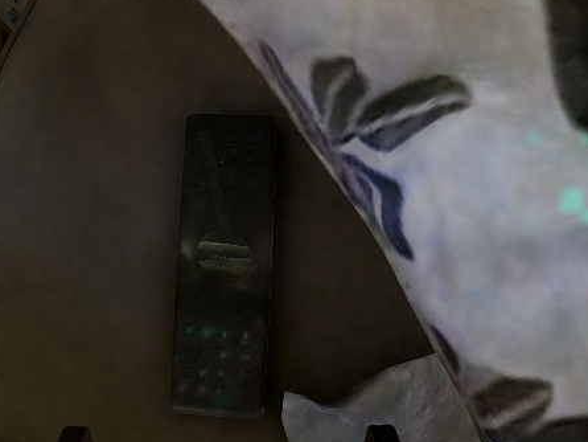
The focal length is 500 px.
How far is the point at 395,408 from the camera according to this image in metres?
0.250

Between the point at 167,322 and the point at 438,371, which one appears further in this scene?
the point at 167,322

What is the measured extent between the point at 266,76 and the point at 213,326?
140mm

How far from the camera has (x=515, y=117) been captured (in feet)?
0.355

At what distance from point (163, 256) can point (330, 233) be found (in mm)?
99

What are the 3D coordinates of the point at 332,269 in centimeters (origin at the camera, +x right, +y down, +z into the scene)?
(2.2, 2.8, 28.8)

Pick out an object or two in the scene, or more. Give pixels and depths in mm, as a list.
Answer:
- black remote (223, 163): 270 mm

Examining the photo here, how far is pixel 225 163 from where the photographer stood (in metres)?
0.270

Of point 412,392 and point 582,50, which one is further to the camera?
point 412,392

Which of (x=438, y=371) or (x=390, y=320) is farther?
(x=390, y=320)

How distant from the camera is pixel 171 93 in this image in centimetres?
29.8

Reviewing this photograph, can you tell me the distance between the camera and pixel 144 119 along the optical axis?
29.5 centimetres

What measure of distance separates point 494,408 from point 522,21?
3.64 inches

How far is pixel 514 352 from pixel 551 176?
0.140 feet

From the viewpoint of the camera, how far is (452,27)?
106 millimetres

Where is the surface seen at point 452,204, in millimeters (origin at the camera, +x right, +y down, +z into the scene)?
(41, -4, 125)

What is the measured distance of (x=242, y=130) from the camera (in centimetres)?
27.3

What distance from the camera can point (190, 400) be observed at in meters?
0.252
